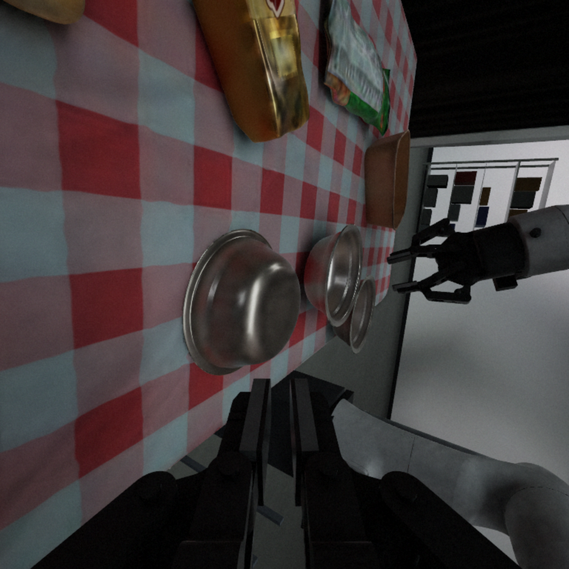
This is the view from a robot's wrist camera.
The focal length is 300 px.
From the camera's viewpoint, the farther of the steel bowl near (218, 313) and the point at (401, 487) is the steel bowl near (218, 313).
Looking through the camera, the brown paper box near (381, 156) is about 49.0 centimeters away.
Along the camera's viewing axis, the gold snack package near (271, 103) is 20.0 centimeters out.
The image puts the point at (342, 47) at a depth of 32.6 centimeters.
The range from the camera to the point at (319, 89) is 33.8 centimeters.
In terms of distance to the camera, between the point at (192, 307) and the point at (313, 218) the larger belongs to the point at (313, 218).
